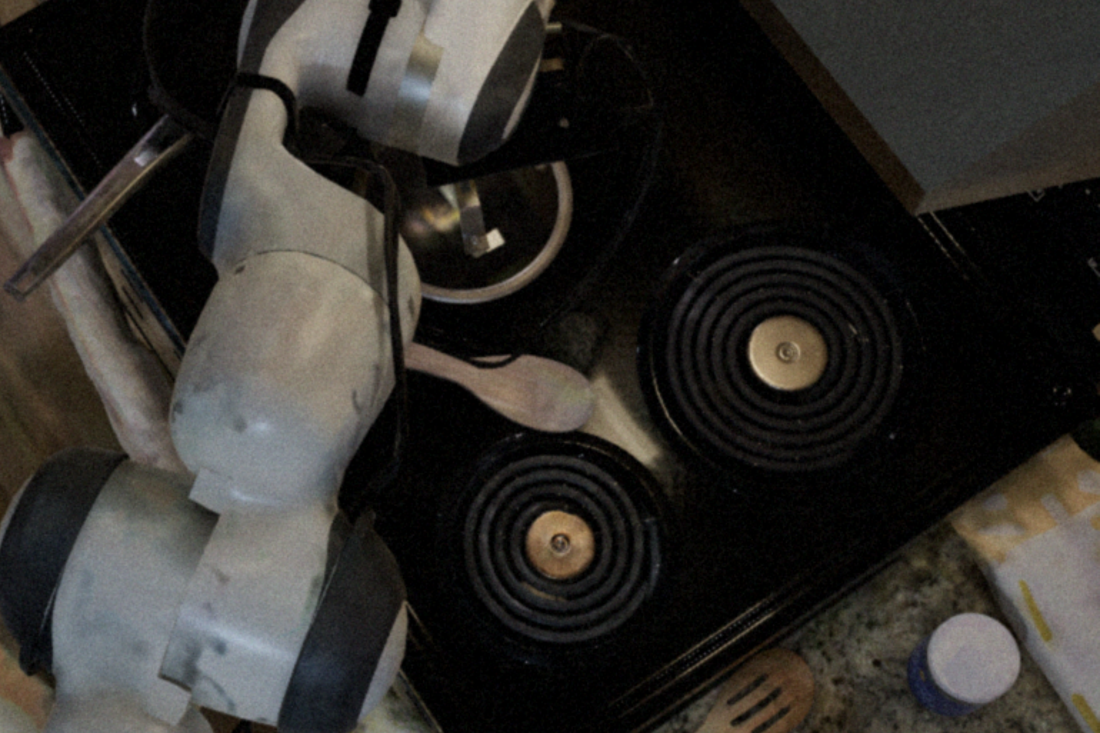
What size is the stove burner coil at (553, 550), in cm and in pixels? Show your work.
Physical size ≈ 14.5 cm
Edge pixels: (547, 454), (560, 642)
Apparent size = √((560 − 547)² + (642 − 454)²) = 188 px
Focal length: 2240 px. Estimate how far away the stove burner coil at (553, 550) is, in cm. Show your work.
Depth = focal length × physical size / apparent size = 2240 × 14.5 / 188 = 172.8 cm
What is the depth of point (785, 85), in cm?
184.4
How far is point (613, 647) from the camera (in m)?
1.684
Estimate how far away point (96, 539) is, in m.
1.126
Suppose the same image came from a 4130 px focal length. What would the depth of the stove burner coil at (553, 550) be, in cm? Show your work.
Depth = focal length × physical size / apparent size = 4130 × 14.5 / 188 = 318.5 cm
